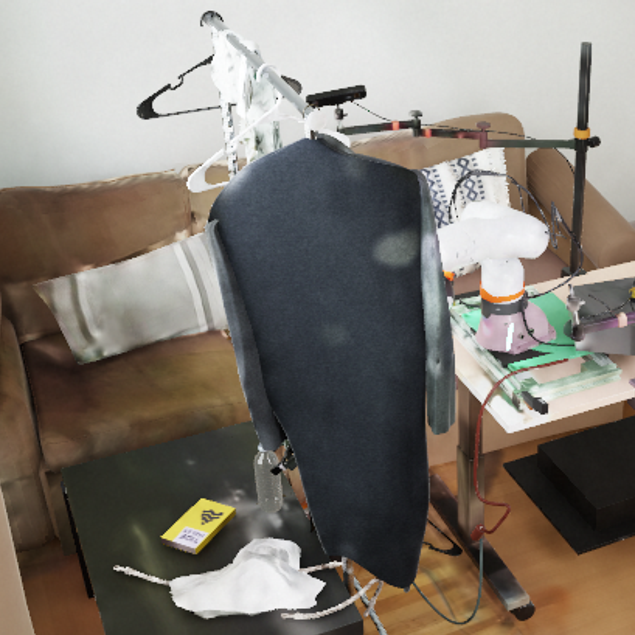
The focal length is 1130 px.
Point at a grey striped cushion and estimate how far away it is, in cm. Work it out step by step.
Position in the image: (128, 303)
Opposite edges: (119, 262), (145, 345)
Apparent size = sqrt((145 - 119)^2 + (345 - 262)^2) = 87 px
Real size: about 28.0 cm
Depth = focal length * real size / apparent size = 1130 * 28.0 / 87 = 363.7 cm
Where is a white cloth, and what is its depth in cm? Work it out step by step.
Position in the image: (249, 586)
Opposite edges: (170, 587), (299, 571)
Apparent size = sqrt((299 - 170)^2 + (587 - 571)^2) = 130 px
Real size: about 30.6 cm
Depth = focal length * real size / apparent size = 1130 * 30.6 / 130 = 266.0 cm
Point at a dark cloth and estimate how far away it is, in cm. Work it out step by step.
Position in the image: (326, 278)
Opposite edges: (242, 391), (453, 341)
Apparent size = sqrt((453 - 242)^2 + (391 - 341)^2) = 217 px
Real size: about 46.5 cm
Depth = focal length * real size / apparent size = 1130 * 46.5 / 217 = 242.1 cm
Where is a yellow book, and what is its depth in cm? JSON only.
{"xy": [190, 530], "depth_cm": 288.3}
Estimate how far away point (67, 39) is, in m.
3.723
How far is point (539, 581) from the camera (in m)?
3.414
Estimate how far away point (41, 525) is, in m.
3.435
